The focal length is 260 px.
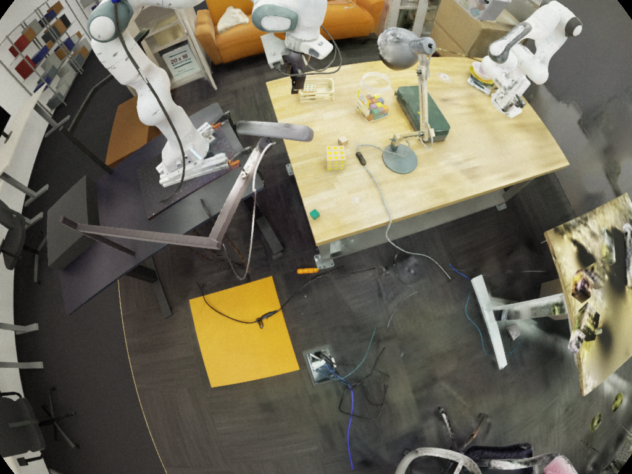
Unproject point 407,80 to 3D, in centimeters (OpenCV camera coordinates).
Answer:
(48.0, -82.0, 116.1)

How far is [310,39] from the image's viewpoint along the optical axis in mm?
542

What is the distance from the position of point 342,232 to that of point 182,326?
1.30 m

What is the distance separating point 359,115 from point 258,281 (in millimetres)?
1114

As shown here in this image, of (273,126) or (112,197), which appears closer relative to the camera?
(273,126)

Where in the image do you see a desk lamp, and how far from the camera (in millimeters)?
(402,49), 608 millimeters

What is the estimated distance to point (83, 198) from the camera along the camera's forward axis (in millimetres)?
902

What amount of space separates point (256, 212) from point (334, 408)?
4.236 feet

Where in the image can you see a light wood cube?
(338, 163)

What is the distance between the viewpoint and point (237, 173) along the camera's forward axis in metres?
0.98

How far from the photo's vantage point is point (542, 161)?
988 millimetres

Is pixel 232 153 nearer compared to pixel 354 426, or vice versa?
pixel 232 153

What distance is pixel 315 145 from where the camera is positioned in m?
1.04

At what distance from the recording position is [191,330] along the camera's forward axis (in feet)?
4.99

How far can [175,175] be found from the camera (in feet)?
3.02

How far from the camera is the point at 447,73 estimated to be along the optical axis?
118.7cm

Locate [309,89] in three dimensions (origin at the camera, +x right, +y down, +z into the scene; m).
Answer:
(-0.030, -0.677, 1.081)

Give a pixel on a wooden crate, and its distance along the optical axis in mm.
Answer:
(323, 91), 1142 mm

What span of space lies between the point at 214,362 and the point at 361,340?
0.92 m

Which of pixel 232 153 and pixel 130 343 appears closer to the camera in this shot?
pixel 232 153

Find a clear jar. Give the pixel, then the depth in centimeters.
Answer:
(376, 105), 97.0 centimeters
